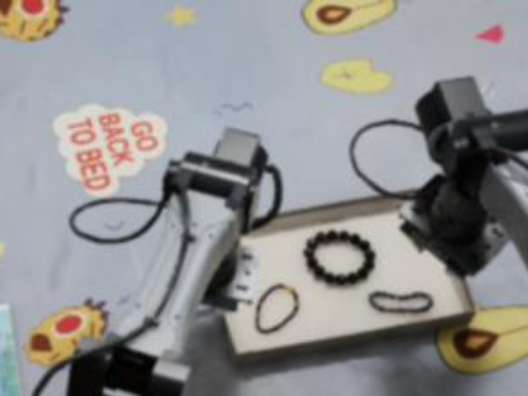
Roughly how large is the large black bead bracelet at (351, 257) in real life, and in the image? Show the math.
Actual span ≈ 9.1 cm
Edges: (305, 257), (376, 257)
Span in pixels = 376 - 305 = 71 px
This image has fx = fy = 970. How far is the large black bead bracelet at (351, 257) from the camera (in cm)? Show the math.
Distance from the camera = focal length * actual span / span in pixels = 970 * 9.1 / 71 = 124.3 cm
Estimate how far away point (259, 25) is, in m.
1.517
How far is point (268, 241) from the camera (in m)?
1.276
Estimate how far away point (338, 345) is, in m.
1.181
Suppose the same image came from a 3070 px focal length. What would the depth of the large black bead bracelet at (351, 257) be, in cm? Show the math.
Distance from the camera = focal length * actual span / span in pixels = 3070 * 9.1 / 71 = 393.5 cm
